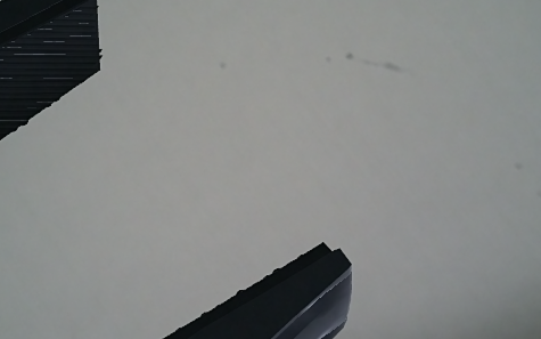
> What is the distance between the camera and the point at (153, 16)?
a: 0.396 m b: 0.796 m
b: 0.796 m
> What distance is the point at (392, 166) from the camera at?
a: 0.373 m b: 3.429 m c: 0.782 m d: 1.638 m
c: 0.782 m
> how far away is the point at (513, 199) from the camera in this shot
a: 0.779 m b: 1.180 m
a: 0.779 m
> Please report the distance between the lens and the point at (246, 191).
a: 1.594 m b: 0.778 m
b: 0.778 m
